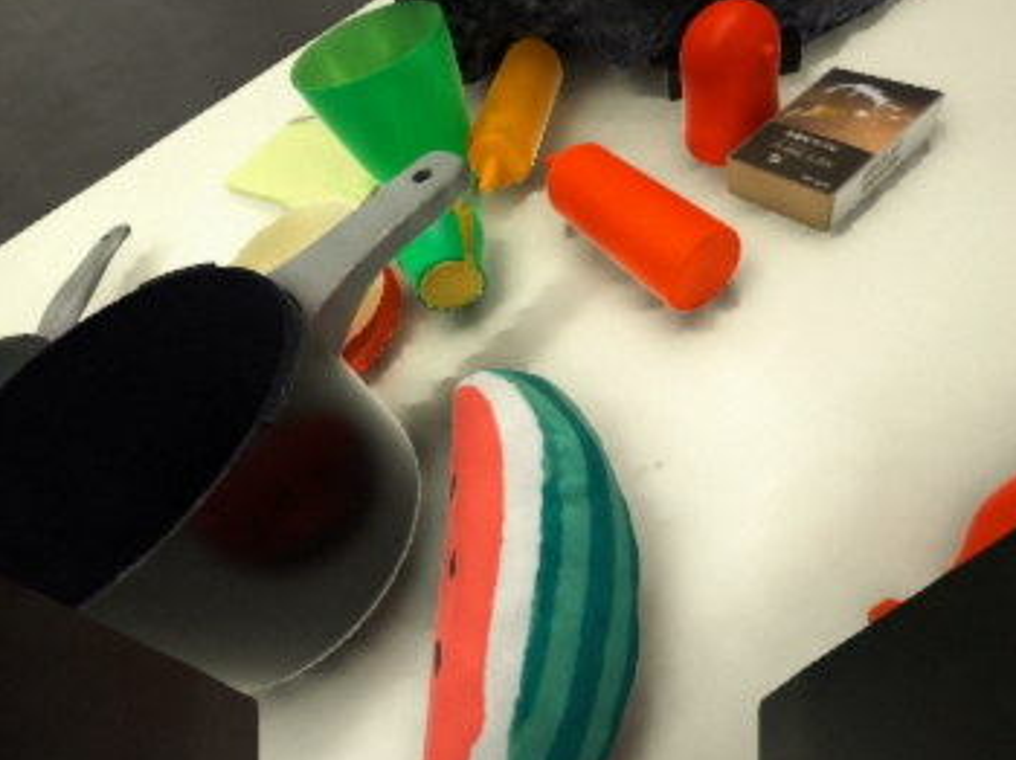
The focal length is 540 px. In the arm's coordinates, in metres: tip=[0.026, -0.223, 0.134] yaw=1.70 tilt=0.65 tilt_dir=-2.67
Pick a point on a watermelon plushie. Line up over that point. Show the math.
Watermelon plushie: at (503, 668)
Where the gripper would land: (577, 738)
Offset right in the picture: about -0.013 m
Offset up in the picture: about 0.013 m
Picture right, in the arm's axes = (cos(yaw), sin(yaw)) = (cos(1.70), sin(1.70)) = (-0.129, 0.992)
Picture up, in the arm's axes = (-sin(yaw), cos(yaw)) = (-0.992, -0.129)
Move = offset right * picture right + offset up * picture up = -0.013 * (-0.129, 0.992) + 0.013 * (-0.992, -0.129) = (-0.011, -0.015) m
Target = tip + move = (0.026, -0.223) + (-0.011, -0.015) = (0.015, -0.238) m
Distance to move = sqrt((-0.011)^2 + (-0.015)^2) = 0.019 m
Lined up already (within 0.02 m)? 0.019 < 0.02, so yes
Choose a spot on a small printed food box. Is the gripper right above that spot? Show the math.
Small printed food box: at (814, 187)
Where the gripper would land: (577, 738)
Offset right in the picture: about 0.096 m
Offset up in the picture: about 0.177 m
Picture right, in the arm's axes = (cos(yaw), sin(yaw)) = (cos(1.70), sin(1.70)) = (-0.129, 0.992)
Picture up, in the arm's axes = (-sin(yaw), cos(yaw)) = (-0.992, -0.129)
Move = offset right * picture right + offset up * picture up = 0.096 * (-0.129, 0.992) + 0.177 * (-0.992, -0.129) = (-0.188, 0.072) m
Target = tip + move = (0.026, -0.223) + (-0.188, 0.072) = (-0.162, -0.151) m
Distance to move = sqrt((-0.188)^2 + 0.072^2) = 0.201 m
Lined up (within 0.02 m)? 0.201 >= 0.02, so no
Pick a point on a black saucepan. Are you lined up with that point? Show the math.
Black saucepan: at (239, 561)
Where the gripper would land: (577, 738)
Offset right in the picture: about -0.070 m
Offset up in the picture: about 0.034 m
Picture right, in the arm's axes = (cos(yaw), sin(yaw)) = (cos(1.70), sin(1.70)) = (-0.129, 0.992)
Picture up, in the arm's axes = (-sin(yaw), cos(yaw)) = (-0.992, -0.129)
Move = offset right * picture right + offset up * picture up = -0.070 * (-0.129, 0.992) + 0.034 * (-0.992, -0.129) = (-0.025, -0.074) m
Target = tip + move = (0.026, -0.223) + (-0.025, -0.074) = (0.001, -0.297) m
Distance to move = sqrt((-0.025)^2 + (-0.074)^2) = 0.078 m
Lined up (within 0.02 m)? 0.078 >= 0.02, so no
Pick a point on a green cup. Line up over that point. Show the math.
Green cup: at (413, 111)
Where the gripper would land: (577, 738)
Offset right in the picture: about -0.064 m
Offset up in the picture: about 0.237 m
Picture right, in the arm's axes = (cos(yaw), sin(yaw)) = (cos(1.70), sin(1.70)) = (-0.129, 0.992)
Picture up, in the arm's axes = (-sin(yaw), cos(yaw)) = (-0.992, -0.129)
Move = offset right * picture right + offset up * picture up = -0.064 * (-0.129, 0.992) + 0.237 * (-0.992, -0.129) = (-0.227, -0.094) m
Target = tip + move = (0.026, -0.223) + (-0.227, -0.094) = (-0.201, -0.317) m
Distance to move = sqrt((-0.227)^2 + (-0.094)^2) = 0.246 m
Lined up already (within 0.02 m)? 0.246 >= 0.02, so no
